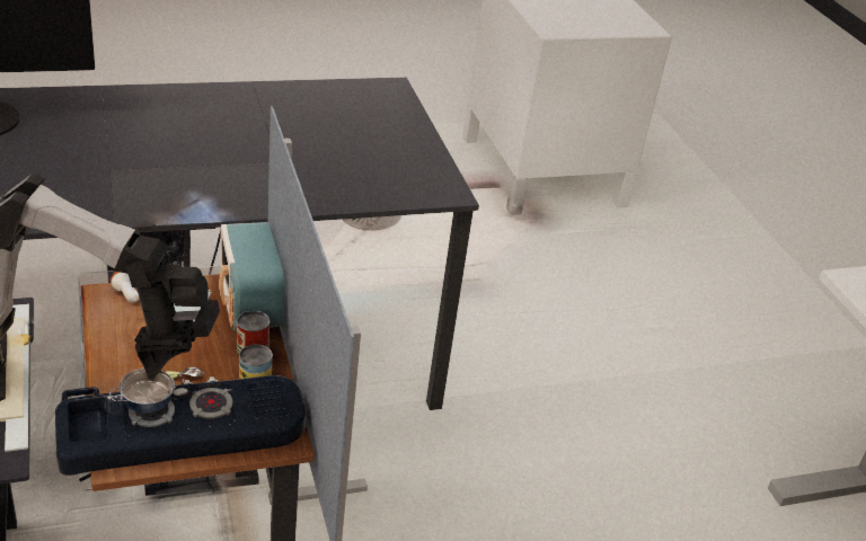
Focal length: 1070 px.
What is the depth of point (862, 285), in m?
2.62
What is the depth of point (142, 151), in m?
2.75
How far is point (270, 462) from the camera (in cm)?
200.9
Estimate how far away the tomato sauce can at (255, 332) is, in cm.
214.0
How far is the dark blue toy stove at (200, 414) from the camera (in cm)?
195.2
